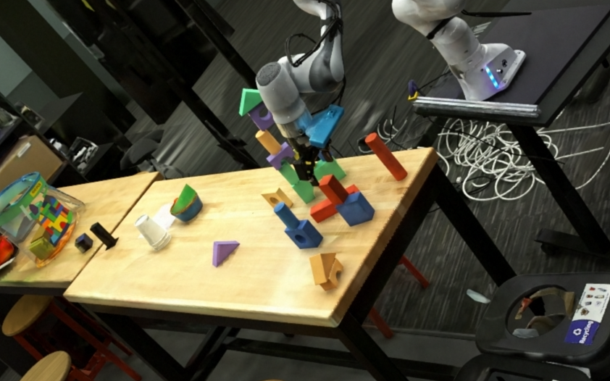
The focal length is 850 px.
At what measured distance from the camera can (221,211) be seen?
9.511ft

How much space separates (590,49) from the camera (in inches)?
96.45

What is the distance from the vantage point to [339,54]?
6.828ft

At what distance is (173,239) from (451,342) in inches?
43.73

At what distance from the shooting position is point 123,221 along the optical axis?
338.8 cm

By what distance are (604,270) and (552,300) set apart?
0.651m

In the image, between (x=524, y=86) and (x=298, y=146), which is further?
(x=524, y=86)

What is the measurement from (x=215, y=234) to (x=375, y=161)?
625 mm

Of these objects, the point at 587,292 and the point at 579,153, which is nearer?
the point at 587,292

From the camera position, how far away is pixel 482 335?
2374 millimetres

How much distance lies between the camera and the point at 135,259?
3.039 meters

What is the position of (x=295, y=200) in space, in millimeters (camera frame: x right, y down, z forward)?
(-28, 30, 2626)

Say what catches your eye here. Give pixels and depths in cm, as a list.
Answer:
- upright red block (332, 194): 226.2 cm
- red cylinder (383, 155): 229.1 cm

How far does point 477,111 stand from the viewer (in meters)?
2.554

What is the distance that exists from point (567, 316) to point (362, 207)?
60.7 centimetres

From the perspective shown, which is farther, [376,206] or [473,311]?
[473,311]

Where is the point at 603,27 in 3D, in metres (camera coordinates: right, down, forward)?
(0.875, -0.478, 2.493)

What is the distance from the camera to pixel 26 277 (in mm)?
3596
